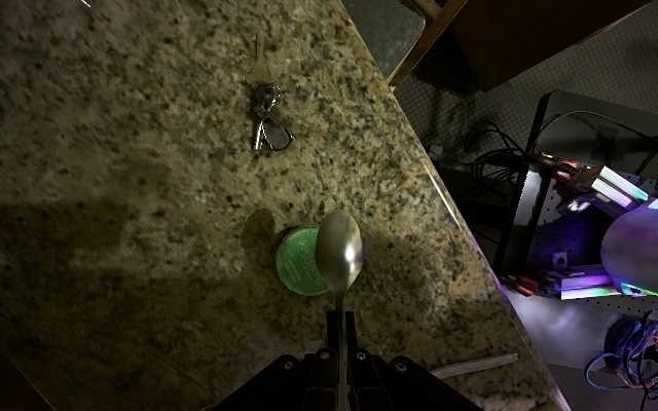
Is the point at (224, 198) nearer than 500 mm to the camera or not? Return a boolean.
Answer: true
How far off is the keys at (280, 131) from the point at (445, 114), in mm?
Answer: 1249
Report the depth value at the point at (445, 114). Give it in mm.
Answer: 1173
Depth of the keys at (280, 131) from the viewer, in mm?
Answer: 211
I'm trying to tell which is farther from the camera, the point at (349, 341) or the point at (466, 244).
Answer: point at (466, 244)
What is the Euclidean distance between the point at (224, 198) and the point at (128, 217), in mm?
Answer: 100
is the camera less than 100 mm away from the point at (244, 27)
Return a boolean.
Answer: false
